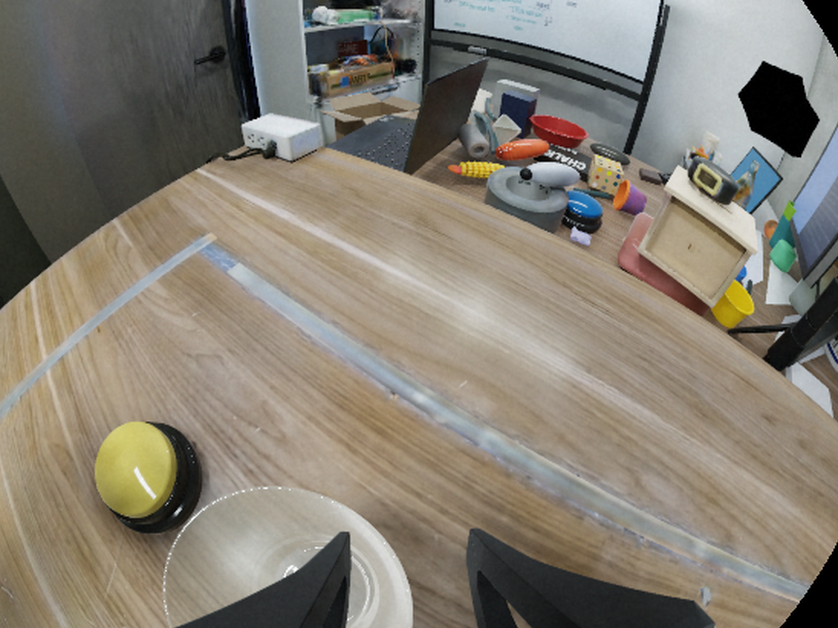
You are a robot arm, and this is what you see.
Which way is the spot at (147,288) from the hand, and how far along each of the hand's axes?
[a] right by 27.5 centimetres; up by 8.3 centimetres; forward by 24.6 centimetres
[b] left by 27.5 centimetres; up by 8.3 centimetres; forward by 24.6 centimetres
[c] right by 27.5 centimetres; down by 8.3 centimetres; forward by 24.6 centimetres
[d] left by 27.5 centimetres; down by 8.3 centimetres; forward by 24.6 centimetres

[b]

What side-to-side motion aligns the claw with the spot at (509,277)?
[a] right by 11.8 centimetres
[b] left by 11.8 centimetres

[a]

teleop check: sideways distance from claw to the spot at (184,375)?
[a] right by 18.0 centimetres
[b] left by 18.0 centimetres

[b]

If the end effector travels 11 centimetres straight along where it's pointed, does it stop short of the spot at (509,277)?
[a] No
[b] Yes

[b]

